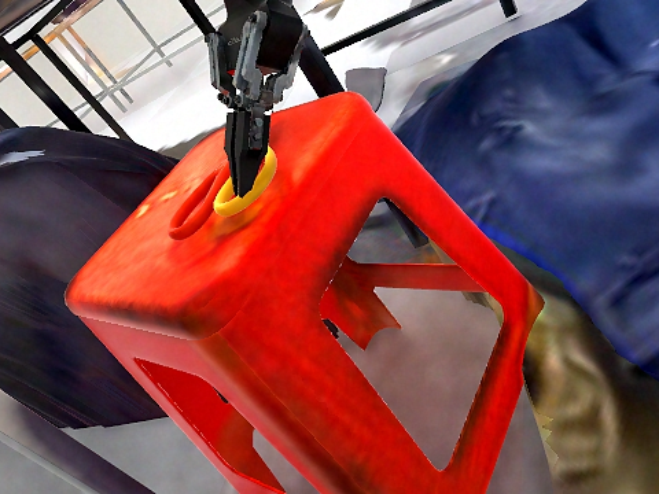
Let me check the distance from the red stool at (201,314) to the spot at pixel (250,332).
I get 37 mm.

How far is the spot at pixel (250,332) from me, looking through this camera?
About 382 mm.

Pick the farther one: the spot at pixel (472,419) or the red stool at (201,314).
The more distant is the spot at pixel (472,419).

